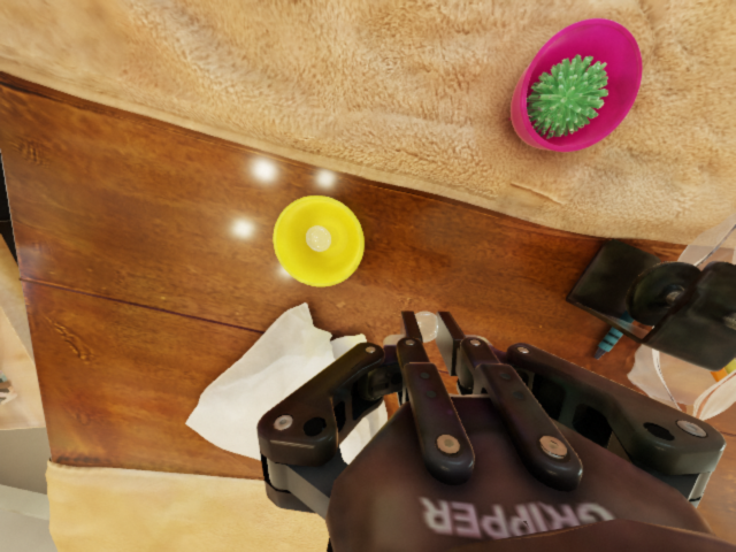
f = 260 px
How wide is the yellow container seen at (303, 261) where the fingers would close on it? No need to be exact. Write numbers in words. six centimetres
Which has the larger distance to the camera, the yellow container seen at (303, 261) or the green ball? the yellow container
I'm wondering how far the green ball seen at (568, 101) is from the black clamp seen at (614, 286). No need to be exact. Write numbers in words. fifteen centimetres
